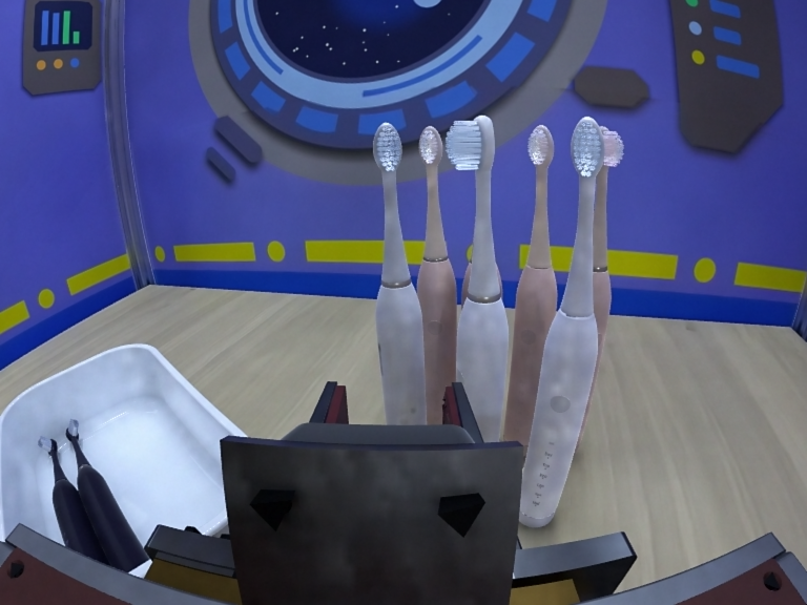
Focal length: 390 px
### Tell me which way, left or right, the TCP should go for point (247,422). Return JSON.
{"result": "left"}

### Estimate the sideways and vertical offset of point (586,492) from the gripper's line of sight. Measure in cm. No need to be exact. Return JSON. Positive means left and down.
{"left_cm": -12, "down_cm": 10}

### Up-down offset from the TCP line to point (247,422), per the wrist camera in cm? No need to be exact. Return JSON. Positive means down.
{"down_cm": 11}

### I need to line up with point (617,348). How far sideways in cm? No need to be exact. Return JSON. Use signs: + is left.
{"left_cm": -23}

